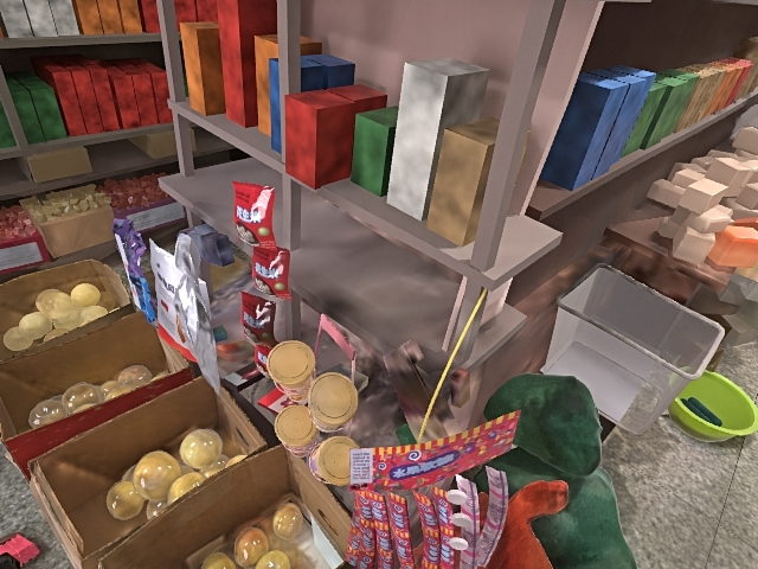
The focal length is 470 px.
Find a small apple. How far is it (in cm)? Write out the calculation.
Location: (284, 528)
Edge pixels: (272, 522), (302, 522)
Span in the image = 302 - 272 = 30 px
Physical span: about 7.3 cm
Depth = focal length * physical span / span in the image = 470 * 7.3 / 30 = 114.4 cm
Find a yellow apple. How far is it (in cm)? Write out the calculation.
Location: (121, 494)
Edge pixels: (112, 486), (134, 516)
Span in the image = sqrt((134 - 112)^2 + (516 - 486)^2) = 37 px
Physical span: about 8.8 cm
Depth = focal length * physical span / span in the image = 470 * 8.8 / 37 = 111.8 cm
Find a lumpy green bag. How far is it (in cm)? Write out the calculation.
Location: (563, 424)
Edge pixels: (530, 453), (576, 378)
Span in the image = sqrt((576 - 530)^2 + (453 - 378)^2) = 88 px
Physical span: about 23.8 cm
Depth = focal length * physical span / span in the image = 470 * 23.8 / 88 = 127.1 cm
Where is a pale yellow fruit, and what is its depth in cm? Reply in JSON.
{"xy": [51, 302], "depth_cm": 143.6}
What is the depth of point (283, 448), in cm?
108.9
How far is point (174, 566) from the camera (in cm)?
102.7
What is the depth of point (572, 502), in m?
1.17
